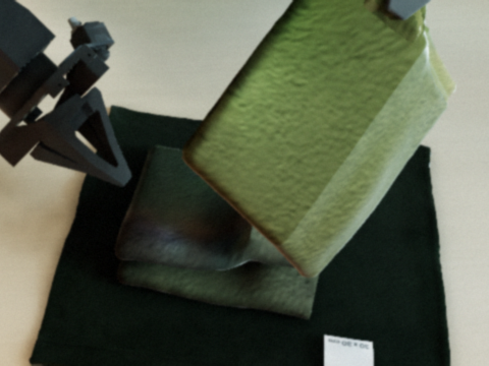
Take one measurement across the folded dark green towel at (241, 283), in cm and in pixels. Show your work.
Actual size ~ 15.1 cm
Edges: (120, 263), (314, 295)
Size in the image = sqrt((314 - 120)**2 + (295 - 263)**2) = 197 px
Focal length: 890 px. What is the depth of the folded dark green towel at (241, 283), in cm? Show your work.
Depth = focal length * actual size / size in the image = 890 * 15.1 / 197 = 68.2 cm
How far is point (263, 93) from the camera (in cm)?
52.5
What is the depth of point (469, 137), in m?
0.881
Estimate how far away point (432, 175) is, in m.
0.833
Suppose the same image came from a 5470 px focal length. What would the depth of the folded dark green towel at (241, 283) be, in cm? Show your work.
Depth = focal length * actual size / size in the image = 5470 * 15.1 / 197 = 419.3 cm
